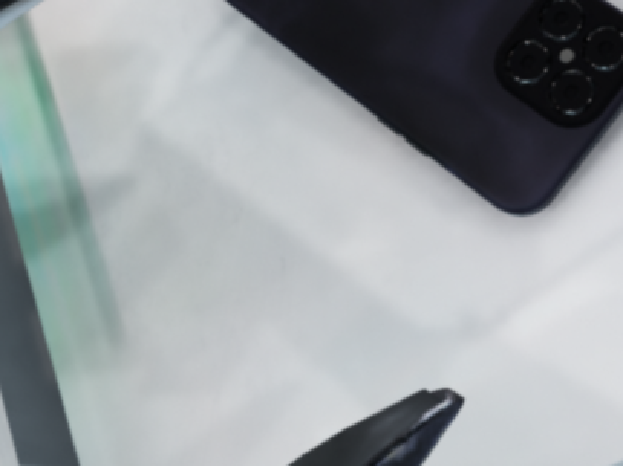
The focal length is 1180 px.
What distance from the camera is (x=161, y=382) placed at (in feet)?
1.507

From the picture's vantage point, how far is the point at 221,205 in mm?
473

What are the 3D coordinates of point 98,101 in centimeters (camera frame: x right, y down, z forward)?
(-9.2, -5.7, 51.5)

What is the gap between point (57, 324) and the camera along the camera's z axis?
0.488 meters

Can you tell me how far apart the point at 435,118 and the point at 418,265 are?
2.11 inches

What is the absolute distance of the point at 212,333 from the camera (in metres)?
0.457

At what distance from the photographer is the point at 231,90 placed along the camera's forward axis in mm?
488

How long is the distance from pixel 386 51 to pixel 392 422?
25.8 cm

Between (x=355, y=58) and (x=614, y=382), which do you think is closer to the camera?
(x=614, y=382)

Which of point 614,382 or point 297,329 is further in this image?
point 297,329

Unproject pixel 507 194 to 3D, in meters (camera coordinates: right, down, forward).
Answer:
(0.069, -0.013, 0.410)

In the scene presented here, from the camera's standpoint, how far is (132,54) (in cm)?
51.6

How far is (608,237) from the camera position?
1.321 ft

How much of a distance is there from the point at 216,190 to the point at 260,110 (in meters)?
0.037

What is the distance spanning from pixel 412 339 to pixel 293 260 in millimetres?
60

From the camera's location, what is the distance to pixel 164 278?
0.473m

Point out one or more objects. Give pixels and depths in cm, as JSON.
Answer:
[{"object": "black phone", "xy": [339, 0], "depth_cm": 44.6}]
